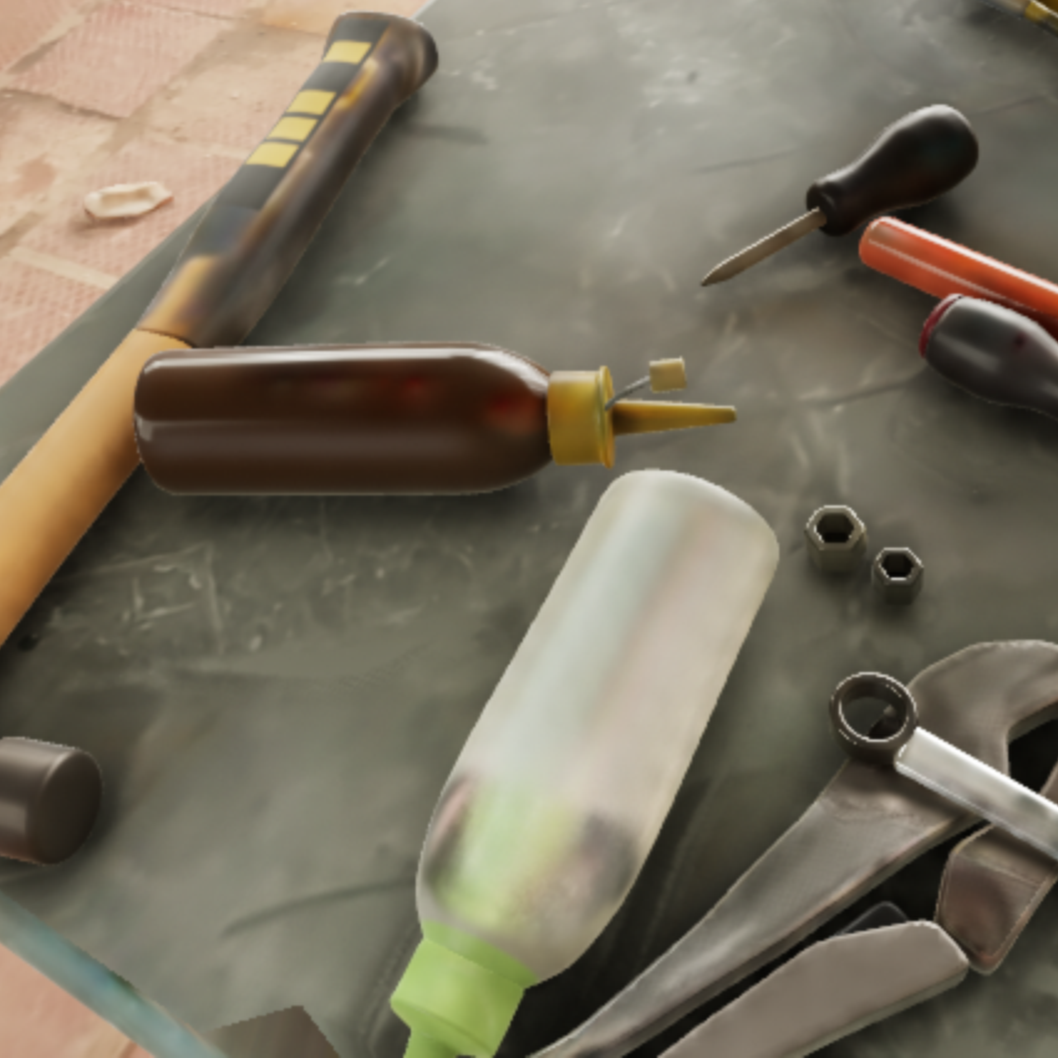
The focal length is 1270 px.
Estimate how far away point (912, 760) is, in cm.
27.5
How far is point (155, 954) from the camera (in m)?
0.284
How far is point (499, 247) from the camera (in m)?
0.425
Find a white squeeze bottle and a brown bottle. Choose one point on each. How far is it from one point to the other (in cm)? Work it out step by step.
White squeeze bottle: at (611, 675), depth ≈ 27.0 cm
Brown bottle: at (205, 407), depth ≈ 33.6 cm
Offset in the image plane ≈ 12.3 cm
Depth offset = 33.6 − 27.0 = 6.6 cm
Distance = √(offset in the image plane² + depth offset²) = √(12.3² + 6.6²) = 14.0 cm
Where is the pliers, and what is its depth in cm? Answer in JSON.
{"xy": [899, 830], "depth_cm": 27.1}
